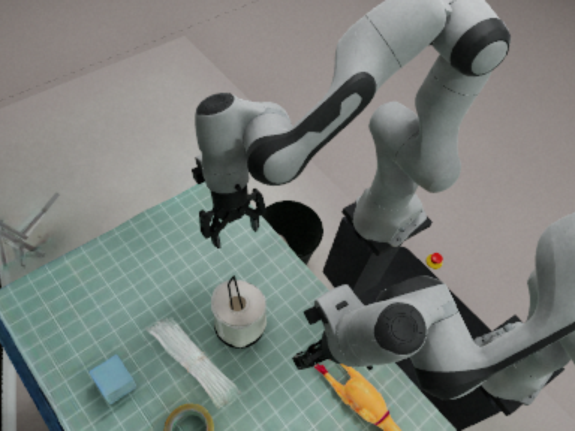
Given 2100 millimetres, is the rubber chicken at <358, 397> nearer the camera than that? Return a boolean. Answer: true
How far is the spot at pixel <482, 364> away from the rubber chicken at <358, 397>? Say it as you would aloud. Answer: four hundred eighty-three millimetres
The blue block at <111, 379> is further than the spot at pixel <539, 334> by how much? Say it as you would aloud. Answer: four hundred one millimetres
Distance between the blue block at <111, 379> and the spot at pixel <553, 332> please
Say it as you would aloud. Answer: eight hundred sixty-six millimetres
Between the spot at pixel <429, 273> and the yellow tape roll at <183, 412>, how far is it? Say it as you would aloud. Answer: one thousand two hundred fifty-five millimetres
